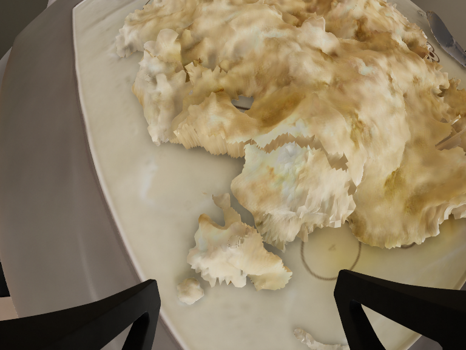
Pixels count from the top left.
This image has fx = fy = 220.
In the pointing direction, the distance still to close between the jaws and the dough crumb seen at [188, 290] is 42 millimetres.
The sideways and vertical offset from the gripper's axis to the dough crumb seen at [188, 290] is 36 millimetres to the left and 36 millimetres down.
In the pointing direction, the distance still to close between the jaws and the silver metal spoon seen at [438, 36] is 127 millimetres.
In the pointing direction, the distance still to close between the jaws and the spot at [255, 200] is 53 millimetres.
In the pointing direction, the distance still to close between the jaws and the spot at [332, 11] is 108 millimetres.
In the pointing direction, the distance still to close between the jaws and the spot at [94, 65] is 157 millimetres.
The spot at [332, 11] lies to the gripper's right.
